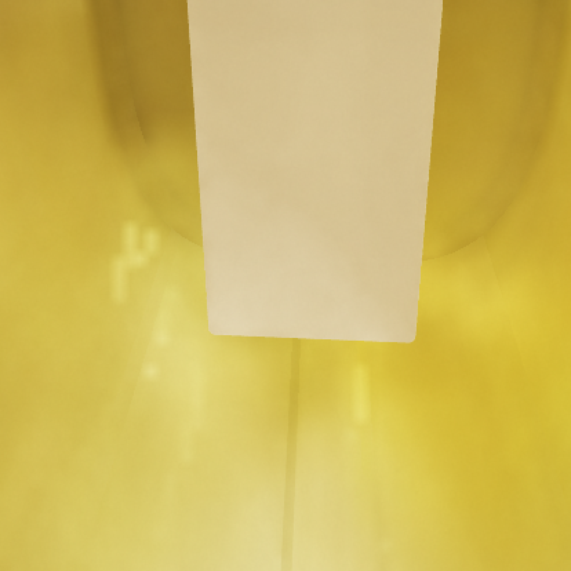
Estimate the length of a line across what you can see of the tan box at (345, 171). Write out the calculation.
Real size ~ 5.6 cm
Endpoints: (198, 171), (428, 171)
Apparent size = 428 - 198 = 230 px
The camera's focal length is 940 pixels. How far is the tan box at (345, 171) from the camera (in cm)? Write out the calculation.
Distance from the camera = focal length * real size / apparent size = 940 * 5.6 / 230 = 22.9 cm
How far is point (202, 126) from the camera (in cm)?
22.4
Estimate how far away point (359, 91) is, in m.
0.217
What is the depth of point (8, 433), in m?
0.266
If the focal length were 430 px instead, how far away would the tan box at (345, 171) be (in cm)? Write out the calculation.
Distance from the camera = focal length * real size / apparent size = 430 * 5.6 / 230 = 10.5 cm
